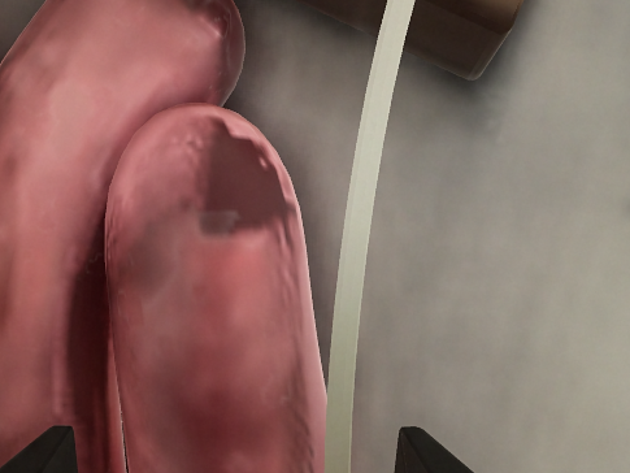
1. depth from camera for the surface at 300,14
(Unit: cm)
Around 14.9cm.
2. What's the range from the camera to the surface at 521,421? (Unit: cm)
Around 15.8cm.
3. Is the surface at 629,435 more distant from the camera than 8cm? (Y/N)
Y.
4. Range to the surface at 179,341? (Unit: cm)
Around 12.1cm.
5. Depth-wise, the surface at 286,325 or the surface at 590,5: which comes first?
The surface at 286,325.
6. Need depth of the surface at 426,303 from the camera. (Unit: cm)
Around 15.5cm.
